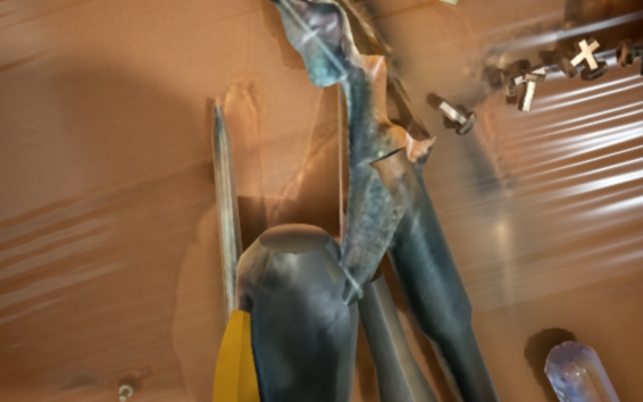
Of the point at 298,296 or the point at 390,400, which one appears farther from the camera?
the point at 390,400

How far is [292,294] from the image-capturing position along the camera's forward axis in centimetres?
12.4

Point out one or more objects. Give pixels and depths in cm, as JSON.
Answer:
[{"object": "small metal hardware", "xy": [582, 55], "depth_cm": 13.3}, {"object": "small purple screwdriver", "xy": [576, 368], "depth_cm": 14.8}]

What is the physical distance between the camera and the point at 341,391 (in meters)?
0.14

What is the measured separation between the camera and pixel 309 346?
0.13 meters

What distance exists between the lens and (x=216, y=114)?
0.14m

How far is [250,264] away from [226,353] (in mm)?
19

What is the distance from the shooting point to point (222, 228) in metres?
0.14

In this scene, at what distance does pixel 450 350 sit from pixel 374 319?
1.8 cm

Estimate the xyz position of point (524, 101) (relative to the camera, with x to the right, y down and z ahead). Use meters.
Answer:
(0.041, -0.020, 0.136)

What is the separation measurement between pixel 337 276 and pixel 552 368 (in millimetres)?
59

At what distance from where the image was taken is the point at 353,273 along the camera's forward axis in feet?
0.42

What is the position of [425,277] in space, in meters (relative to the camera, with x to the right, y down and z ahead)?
(0.021, 0.016, 0.137)

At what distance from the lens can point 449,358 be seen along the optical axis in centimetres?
14.6

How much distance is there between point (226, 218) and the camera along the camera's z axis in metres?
0.14

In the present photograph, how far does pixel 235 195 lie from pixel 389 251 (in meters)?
0.03
